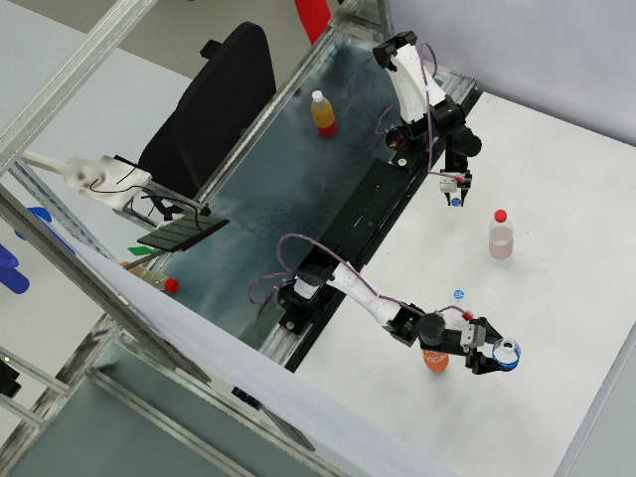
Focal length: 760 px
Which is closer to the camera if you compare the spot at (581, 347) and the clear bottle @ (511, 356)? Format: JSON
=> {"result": "clear bottle @ (511, 356)"}
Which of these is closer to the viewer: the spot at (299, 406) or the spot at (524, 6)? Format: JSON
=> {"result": "spot at (299, 406)"}
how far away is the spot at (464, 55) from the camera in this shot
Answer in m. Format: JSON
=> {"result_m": 2.39}
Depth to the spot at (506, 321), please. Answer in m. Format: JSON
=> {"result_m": 2.05}
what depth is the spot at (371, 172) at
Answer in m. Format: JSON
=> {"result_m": 2.35}
